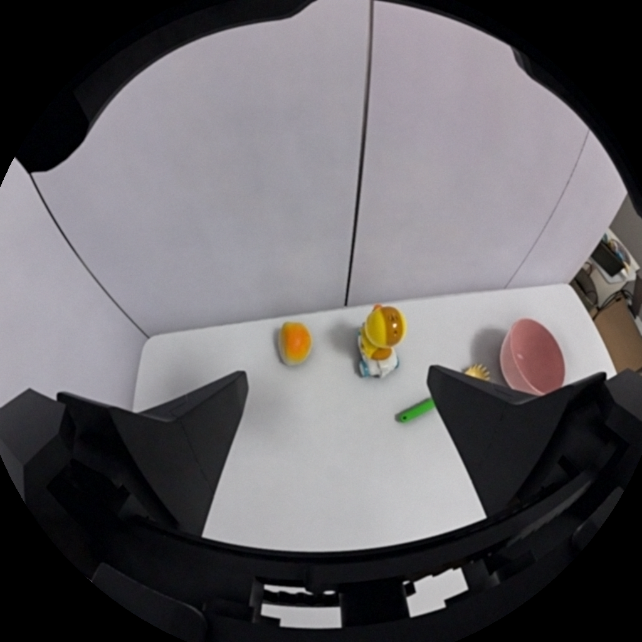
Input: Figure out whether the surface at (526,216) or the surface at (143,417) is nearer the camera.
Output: surface at (143,417)
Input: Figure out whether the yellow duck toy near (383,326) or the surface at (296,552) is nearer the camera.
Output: surface at (296,552)
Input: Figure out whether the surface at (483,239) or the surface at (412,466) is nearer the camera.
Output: surface at (412,466)
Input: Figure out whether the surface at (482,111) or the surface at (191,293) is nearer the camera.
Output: surface at (482,111)
